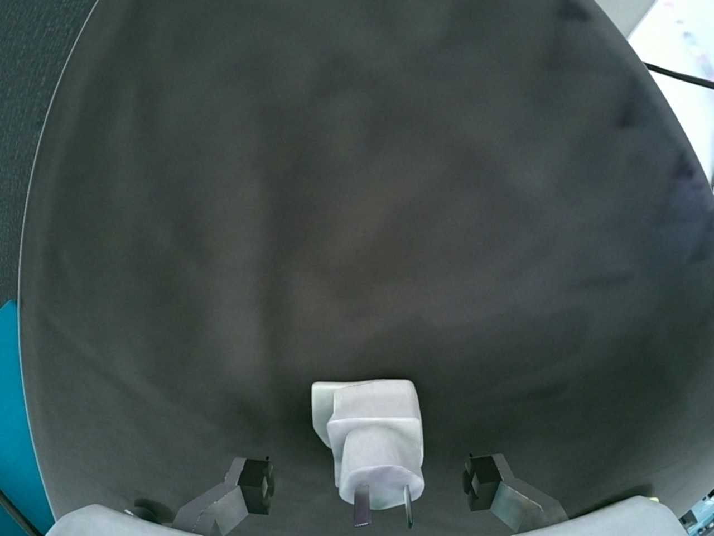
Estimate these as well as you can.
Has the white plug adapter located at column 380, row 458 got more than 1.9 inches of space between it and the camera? Yes
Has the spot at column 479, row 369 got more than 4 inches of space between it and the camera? Yes
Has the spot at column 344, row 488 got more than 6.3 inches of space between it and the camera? No
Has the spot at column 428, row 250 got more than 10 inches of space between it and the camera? No
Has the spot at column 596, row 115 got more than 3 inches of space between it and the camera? Yes
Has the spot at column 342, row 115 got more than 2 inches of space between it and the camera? Yes
